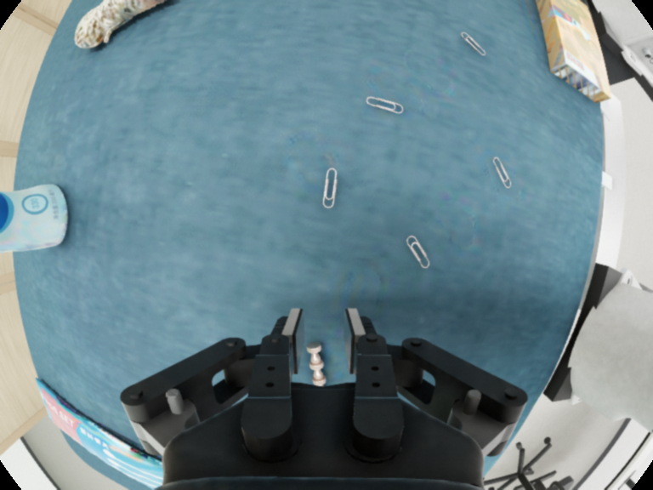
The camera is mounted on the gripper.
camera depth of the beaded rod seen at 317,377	19.8 centimetres
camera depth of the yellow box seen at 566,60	14.1 centimetres
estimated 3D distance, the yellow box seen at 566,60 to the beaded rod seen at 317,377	37.6 centimetres
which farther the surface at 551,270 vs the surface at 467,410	the surface at 551,270
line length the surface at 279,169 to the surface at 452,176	13.0 centimetres
